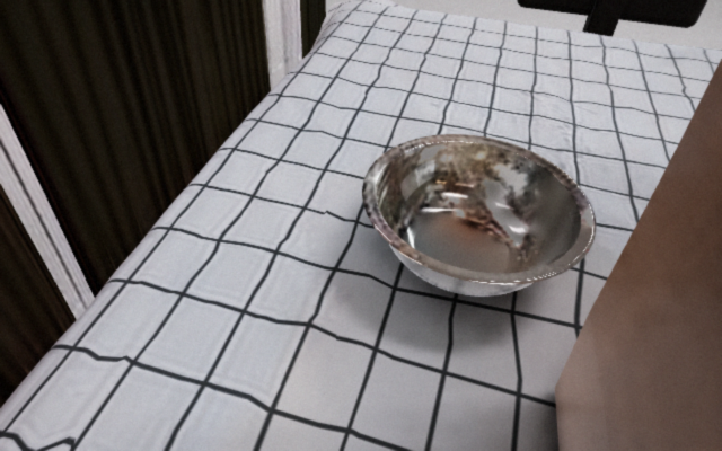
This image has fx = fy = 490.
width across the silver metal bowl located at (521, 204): 13 cm
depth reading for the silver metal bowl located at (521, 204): 33 cm
